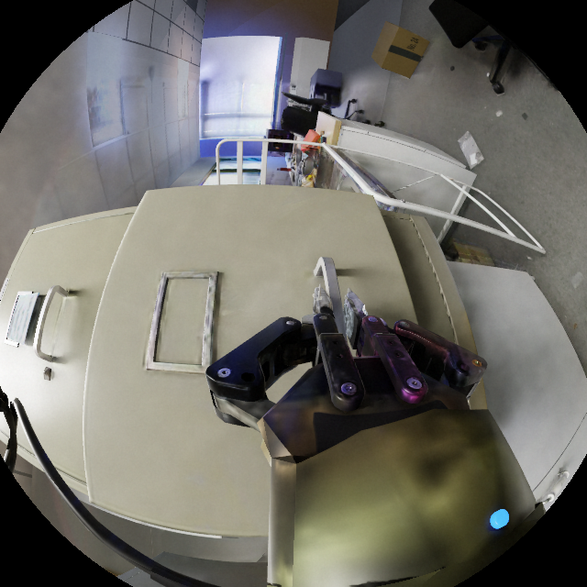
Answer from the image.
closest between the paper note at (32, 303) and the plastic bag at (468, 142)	the paper note
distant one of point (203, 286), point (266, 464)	point (203, 286)
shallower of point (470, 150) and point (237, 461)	point (237, 461)
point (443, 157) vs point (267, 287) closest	point (267, 287)
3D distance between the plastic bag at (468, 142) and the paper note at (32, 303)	72.9 in
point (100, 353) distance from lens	5.6 in
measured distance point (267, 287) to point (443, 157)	49.1 in
